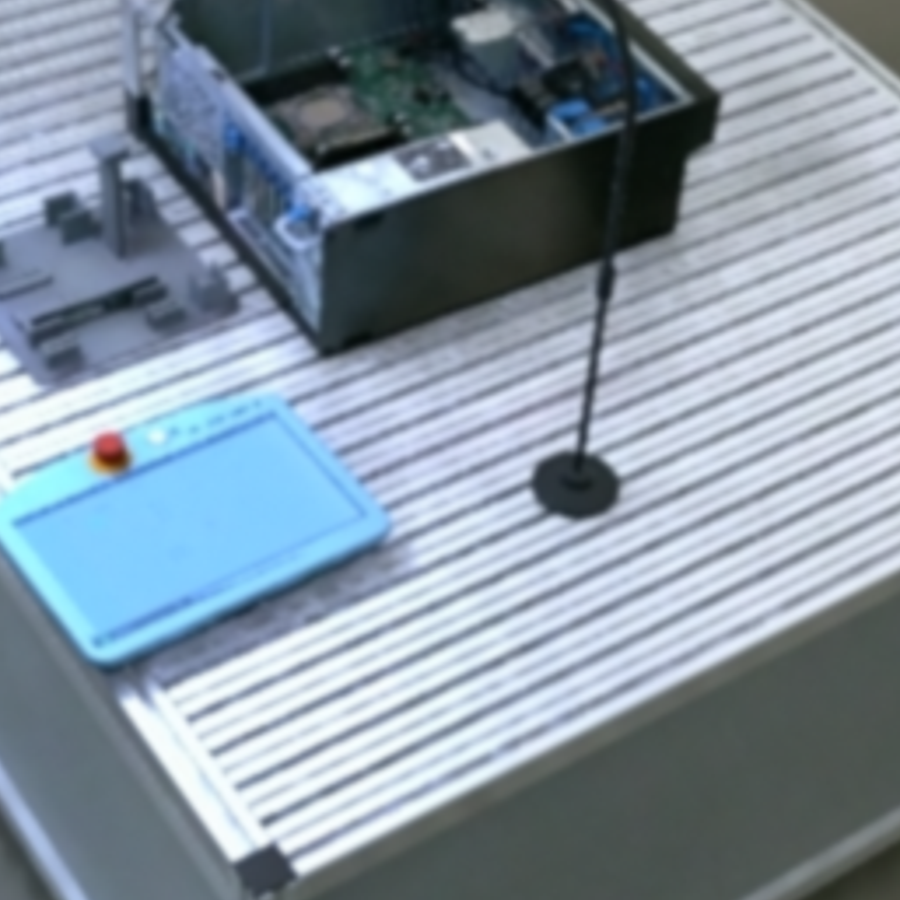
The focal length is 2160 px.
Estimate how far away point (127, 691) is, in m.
1.81
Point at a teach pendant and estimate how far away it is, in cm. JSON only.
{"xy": [176, 513], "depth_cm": 189.9}
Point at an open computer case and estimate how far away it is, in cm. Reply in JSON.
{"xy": [225, 96], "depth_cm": 209.3}
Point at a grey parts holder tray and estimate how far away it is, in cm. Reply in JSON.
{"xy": [68, 267], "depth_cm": 214.1}
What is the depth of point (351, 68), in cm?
236.8
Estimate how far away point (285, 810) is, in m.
1.76
